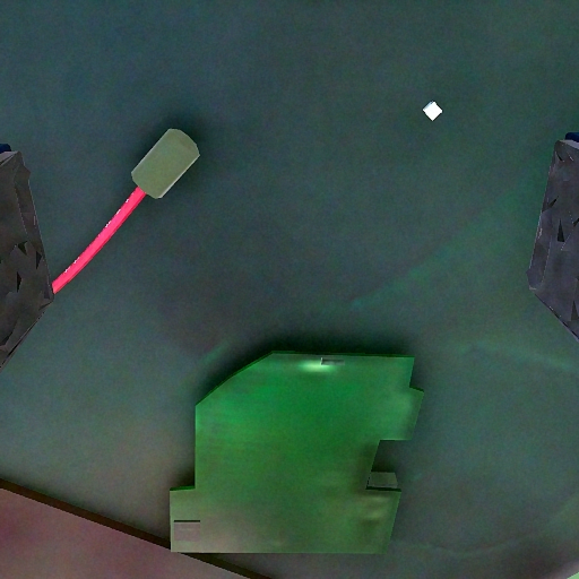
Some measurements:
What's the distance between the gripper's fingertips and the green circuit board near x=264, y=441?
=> approximately 3.3 inches
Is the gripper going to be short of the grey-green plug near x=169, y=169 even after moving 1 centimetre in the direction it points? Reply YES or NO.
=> YES
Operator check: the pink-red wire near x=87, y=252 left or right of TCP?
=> left
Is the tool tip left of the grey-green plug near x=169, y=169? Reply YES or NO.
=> NO
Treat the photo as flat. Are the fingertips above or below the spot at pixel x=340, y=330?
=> above
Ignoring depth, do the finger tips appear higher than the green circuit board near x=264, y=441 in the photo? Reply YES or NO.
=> YES
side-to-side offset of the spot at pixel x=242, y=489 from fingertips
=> left 0.5 inches
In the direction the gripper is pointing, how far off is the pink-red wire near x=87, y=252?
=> approximately 1.3 inches
